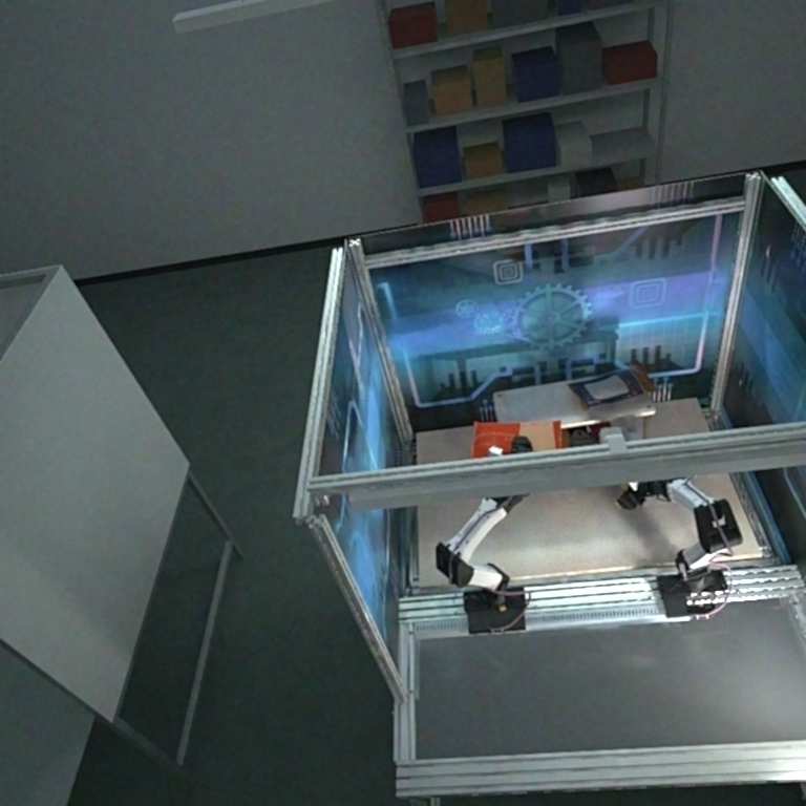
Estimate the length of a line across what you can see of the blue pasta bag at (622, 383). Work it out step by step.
Real size ≈ 24.0 cm
Opposite edges: (579, 399), (647, 375)
Apparent size = √((647 - 579)² + (399 - 375)²) = 72 px
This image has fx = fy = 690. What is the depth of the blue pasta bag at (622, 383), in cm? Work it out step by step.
Depth = focal length × real size / apparent size = 690 × 24.0 / 72 = 230.0 cm
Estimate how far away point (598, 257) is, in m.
2.226
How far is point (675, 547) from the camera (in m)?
2.238
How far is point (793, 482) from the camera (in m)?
2.054
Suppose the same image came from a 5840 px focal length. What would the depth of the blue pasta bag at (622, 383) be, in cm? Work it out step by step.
Depth = focal length × real size / apparent size = 5840 × 24.0 / 72 = 1946.7 cm
